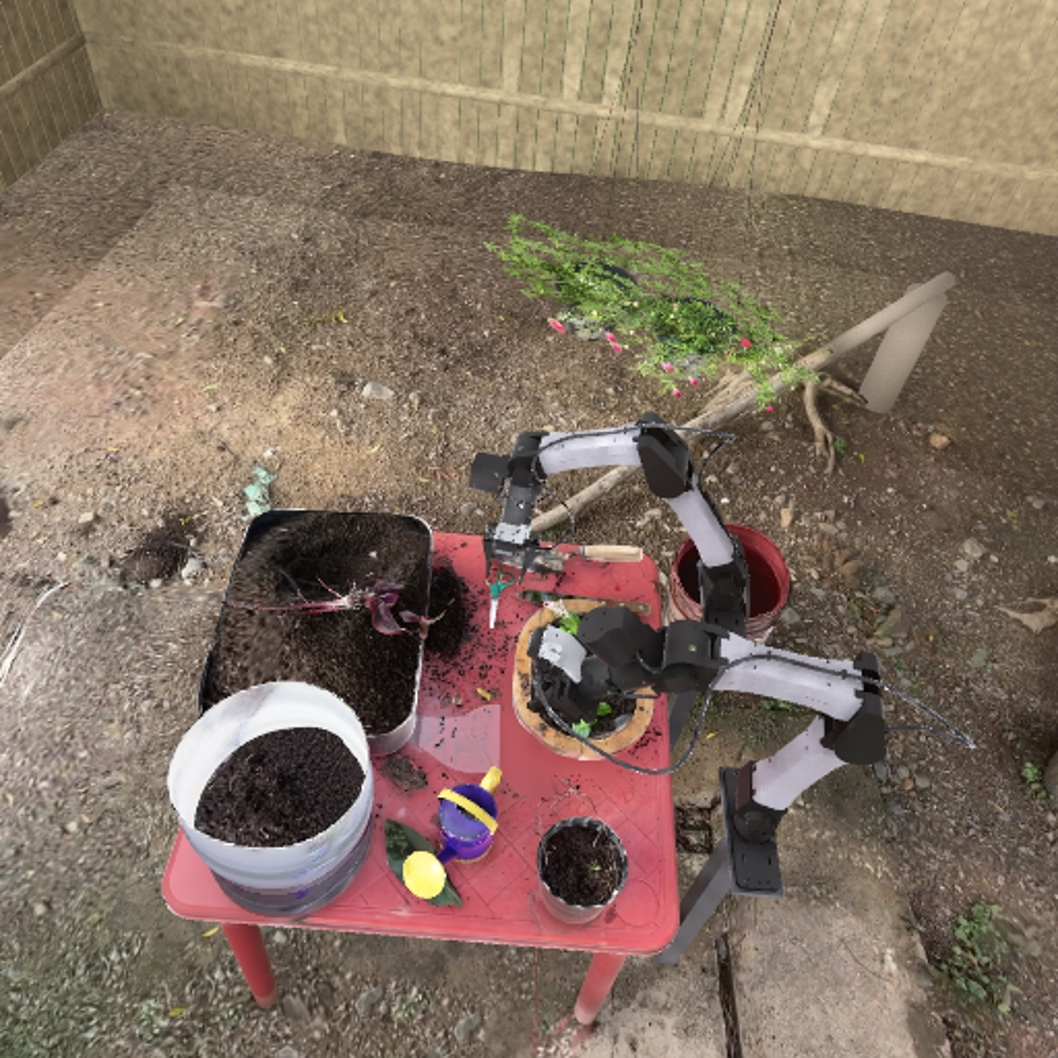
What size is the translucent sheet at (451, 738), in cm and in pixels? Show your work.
Real size ≈ 13.6 cm
Opposite edges: (419, 738), (499, 738)
Apparent size = 499 - 419 = 80 px
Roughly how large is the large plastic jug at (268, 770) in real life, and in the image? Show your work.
Real size ≈ 33.3 cm
Opposite edges: (231, 695), (333, 898)
Apparent size = sqrt((333 - 231)^2 + (898 - 695)^2) = 227 px
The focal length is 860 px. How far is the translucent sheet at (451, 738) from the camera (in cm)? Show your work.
Depth = focal length * real size / apparent size = 860 * 13.6 / 80 = 146.2 cm
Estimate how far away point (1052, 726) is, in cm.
249.1
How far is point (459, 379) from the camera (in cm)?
328.5
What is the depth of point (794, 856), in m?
2.101
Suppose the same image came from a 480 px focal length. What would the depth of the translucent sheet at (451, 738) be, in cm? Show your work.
Depth = focal length * real size / apparent size = 480 * 13.6 / 80 = 81.6 cm
